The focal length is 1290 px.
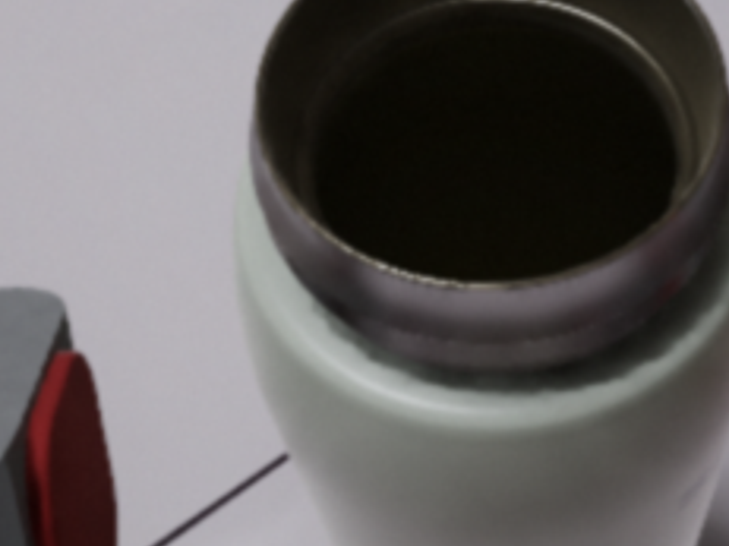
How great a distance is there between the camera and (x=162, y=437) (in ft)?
0.960

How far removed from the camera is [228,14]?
0.352 meters

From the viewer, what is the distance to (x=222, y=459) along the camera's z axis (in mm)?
288

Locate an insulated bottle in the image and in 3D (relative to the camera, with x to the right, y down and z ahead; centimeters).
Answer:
(522, 77), at (2.1, -2.5, 16.6)

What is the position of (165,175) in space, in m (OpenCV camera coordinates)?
(-0.049, -0.024, 0.328)

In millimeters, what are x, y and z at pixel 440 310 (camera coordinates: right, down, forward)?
(7, 4, 119)

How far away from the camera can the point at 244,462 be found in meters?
0.287

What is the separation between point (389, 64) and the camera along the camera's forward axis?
0.155 meters

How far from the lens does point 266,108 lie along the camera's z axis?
0.131 metres

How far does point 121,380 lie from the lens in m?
0.301

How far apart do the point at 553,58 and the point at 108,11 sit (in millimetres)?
224

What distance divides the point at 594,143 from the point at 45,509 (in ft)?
0.283

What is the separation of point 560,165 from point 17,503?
8.9 cm

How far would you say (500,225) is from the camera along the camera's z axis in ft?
0.664
